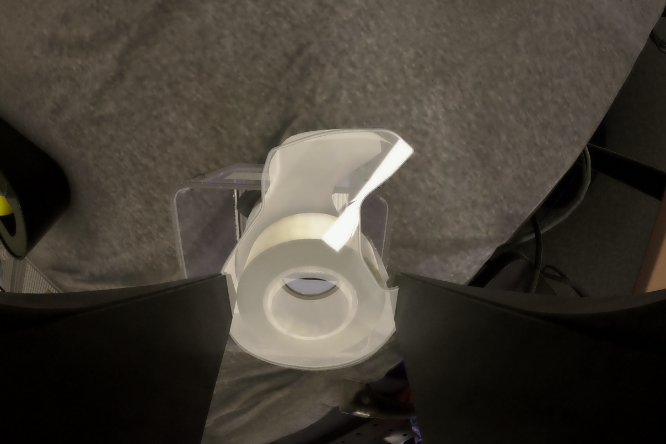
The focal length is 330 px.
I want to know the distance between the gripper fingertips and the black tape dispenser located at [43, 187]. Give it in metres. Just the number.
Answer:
0.221
